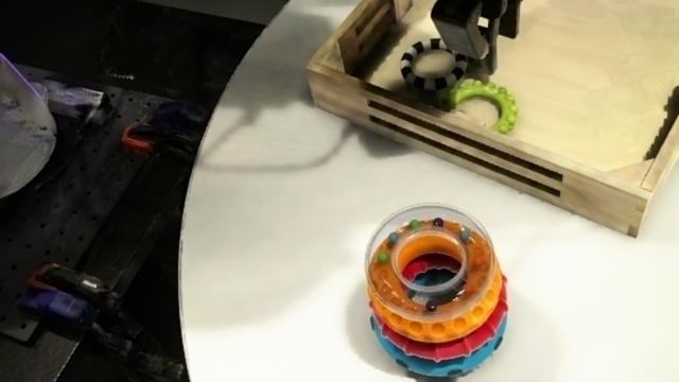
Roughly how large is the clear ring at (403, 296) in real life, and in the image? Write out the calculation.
Real span ≈ 8.2 cm
Opposite edges: (364, 262), (496, 262)
Span in pixels = 496 - 364 = 132 px
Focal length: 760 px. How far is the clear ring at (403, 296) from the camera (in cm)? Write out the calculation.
Distance = focal length · real span / span in pixels = 760 · 8.2 / 132 = 47.2 cm
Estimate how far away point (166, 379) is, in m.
0.760
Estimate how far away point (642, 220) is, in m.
0.551
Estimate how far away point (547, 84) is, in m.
0.667
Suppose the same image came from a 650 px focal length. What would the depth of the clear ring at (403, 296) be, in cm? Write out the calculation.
Distance = focal length · real span / span in pixels = 650 · 8.2 / 132 = 40.4 cm
